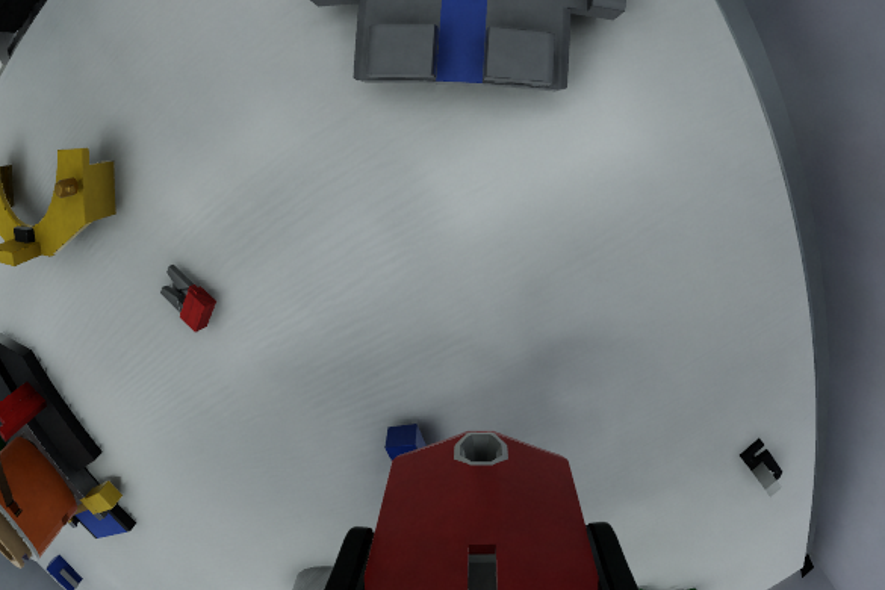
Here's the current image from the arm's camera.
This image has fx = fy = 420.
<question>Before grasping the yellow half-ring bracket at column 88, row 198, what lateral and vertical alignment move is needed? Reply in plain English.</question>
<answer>Needs 17.4 cm to the left and 9.5 cm up to point at the yellow half-ring bracket at column 88, row 198.</answer>
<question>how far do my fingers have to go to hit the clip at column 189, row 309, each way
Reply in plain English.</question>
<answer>To get to the clip at column 189, row 309: 12.7 cm to the left, 4.1 cm up and 7.7 cm forward.</answer>
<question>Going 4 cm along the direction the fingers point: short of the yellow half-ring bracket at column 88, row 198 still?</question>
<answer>Yes.</answer>
